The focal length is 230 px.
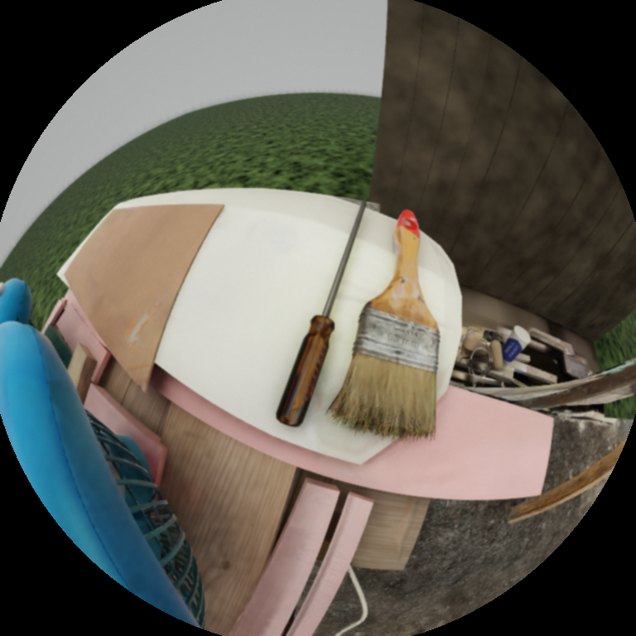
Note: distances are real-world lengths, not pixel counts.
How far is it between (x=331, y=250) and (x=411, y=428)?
15.8cm

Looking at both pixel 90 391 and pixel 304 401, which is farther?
pixel 90 391

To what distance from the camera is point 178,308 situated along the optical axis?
7.03 inches

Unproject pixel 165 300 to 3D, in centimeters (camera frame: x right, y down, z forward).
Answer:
(-14.3, -1.7, 18.1)

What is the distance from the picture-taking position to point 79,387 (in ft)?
0.501

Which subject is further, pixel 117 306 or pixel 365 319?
pixel 117 306

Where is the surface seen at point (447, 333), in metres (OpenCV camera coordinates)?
(0.115, 0.014, 0.180)

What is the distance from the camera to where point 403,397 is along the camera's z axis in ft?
0.465

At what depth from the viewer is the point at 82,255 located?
263 mm

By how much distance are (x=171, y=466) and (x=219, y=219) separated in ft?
0.847

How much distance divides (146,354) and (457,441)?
283mm

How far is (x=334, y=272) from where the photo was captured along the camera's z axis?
0.188 metres

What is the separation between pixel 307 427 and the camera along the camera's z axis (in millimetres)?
140

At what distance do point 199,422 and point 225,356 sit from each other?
69 mm

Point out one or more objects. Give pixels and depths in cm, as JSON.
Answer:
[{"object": "brown cardboard sheet", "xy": [131, 324], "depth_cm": 17.4}, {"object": "narrow pink slat", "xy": [355, 520], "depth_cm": 11.3}, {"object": "paintbrush", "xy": [387, 369], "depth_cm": 14.8}, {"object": "screwdriver", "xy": [297, 402], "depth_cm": 12.9}]

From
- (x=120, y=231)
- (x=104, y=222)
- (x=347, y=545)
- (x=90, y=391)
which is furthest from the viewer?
(x=104, y=222)

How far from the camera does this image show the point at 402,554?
11.1cm

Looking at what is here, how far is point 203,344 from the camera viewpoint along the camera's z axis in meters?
0.161
